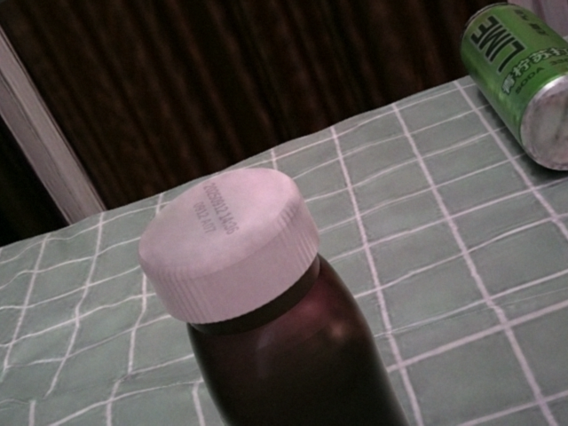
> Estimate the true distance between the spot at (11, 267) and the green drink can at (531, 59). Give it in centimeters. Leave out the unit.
39.8
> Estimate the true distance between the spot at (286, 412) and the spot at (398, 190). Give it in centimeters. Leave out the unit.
32.6
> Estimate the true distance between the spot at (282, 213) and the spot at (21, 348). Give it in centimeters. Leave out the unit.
37.6
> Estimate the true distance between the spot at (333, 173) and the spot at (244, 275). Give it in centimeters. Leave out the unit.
37.0
